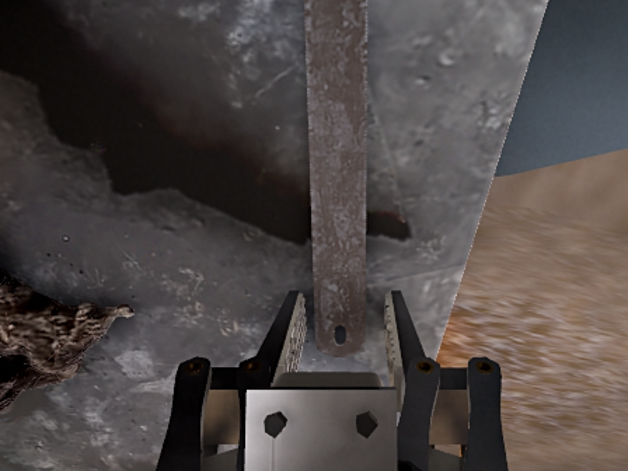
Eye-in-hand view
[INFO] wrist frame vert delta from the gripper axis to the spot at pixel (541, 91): 98 mm up
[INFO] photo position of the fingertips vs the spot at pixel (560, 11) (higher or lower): lower
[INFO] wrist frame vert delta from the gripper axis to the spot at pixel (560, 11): 175 mm up
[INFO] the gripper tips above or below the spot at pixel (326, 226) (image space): below
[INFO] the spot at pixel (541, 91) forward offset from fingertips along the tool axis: 281 mm
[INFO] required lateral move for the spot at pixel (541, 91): right
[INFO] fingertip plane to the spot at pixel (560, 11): 282 mm
